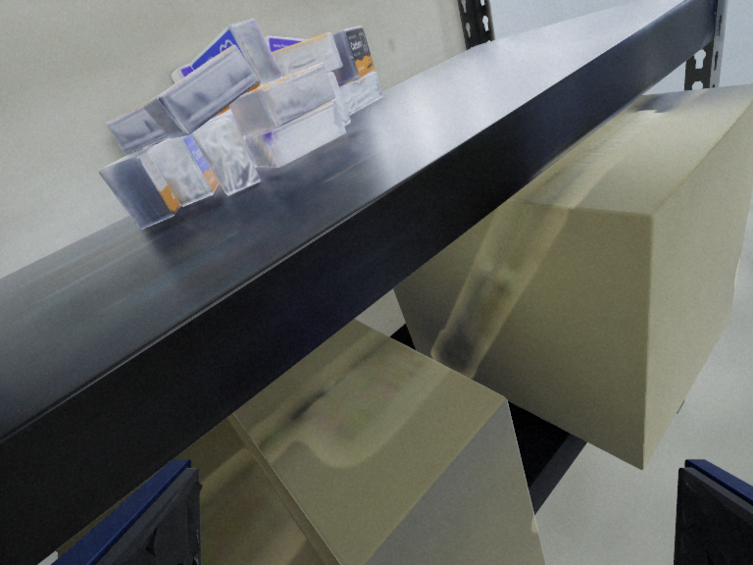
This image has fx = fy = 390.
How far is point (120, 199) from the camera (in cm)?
34.0
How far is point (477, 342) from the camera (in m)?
0.519
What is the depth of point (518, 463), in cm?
26.9
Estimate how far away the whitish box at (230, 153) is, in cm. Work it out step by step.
True size ≈ 3.4 cm
Edges: (209, 164), (245, 146)
Apparent size = √((245 - 209)² + (164 - 146)²) = 40 px
Distance = focal length · true size / apparent size = 390 · 3.4 / 40 = 33.1 cm
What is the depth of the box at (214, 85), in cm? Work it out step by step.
True size ≈ 9.7 cm
Edges: (158, 125), (247, 64)
Apparent size = √((247 - 158)² + (125 - 64)²) = 108 px
Distance = focal length · true size / apparent size = 390 · 9.7 / 108 = 35.0 cm
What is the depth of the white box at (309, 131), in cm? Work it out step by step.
True size ≈ 9.8 cm
Edges: (251, 155), (341, 119)
Apparent size = √((341 - 251)² + (155 - 119)²) = 97 px
Distance = focal length · true size / apparent size = 390 · 9.8 / 97 = 39.4 cm
